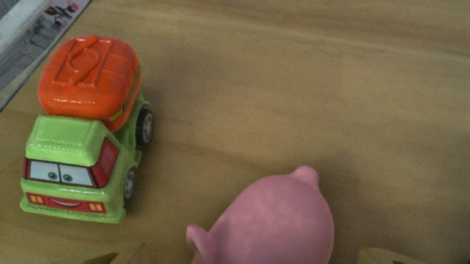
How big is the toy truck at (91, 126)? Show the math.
Real span ~ 5.5 cm
Endpoints: (73, 219), (110, 36)
Span in pixels = sqrt((110 - 73)**2 + (219 - 36)**2) = 187 px
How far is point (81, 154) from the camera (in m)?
0.102
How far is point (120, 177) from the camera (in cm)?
11.4
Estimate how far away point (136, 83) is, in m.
0.121
